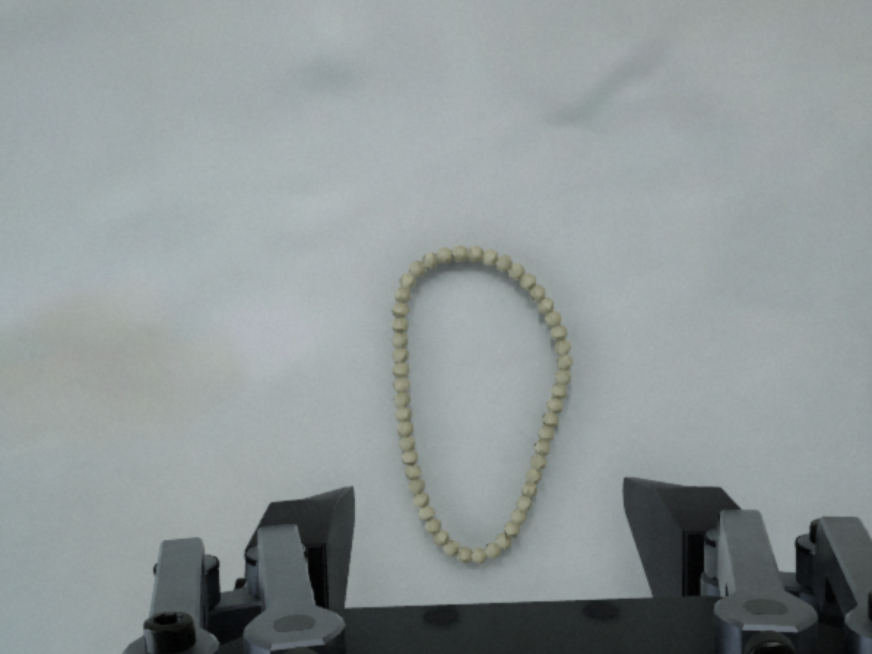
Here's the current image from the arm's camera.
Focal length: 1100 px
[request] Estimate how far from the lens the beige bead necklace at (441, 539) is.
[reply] 256 millimeters
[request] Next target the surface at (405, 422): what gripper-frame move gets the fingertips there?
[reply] 18 millimeters left; 9 millimeters up; 21 millimeters forward
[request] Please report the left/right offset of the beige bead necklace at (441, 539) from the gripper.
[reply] 10 millimeters left
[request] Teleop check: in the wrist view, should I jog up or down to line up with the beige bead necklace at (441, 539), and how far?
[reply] 18 millimeters down
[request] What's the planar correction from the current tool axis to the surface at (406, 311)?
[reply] 18 millimeters left; 35 millimeters up
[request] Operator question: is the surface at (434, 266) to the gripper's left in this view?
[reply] yes
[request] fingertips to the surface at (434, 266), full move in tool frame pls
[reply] 11 millimeters left; 45 millimeters up; 20 millimeters forward
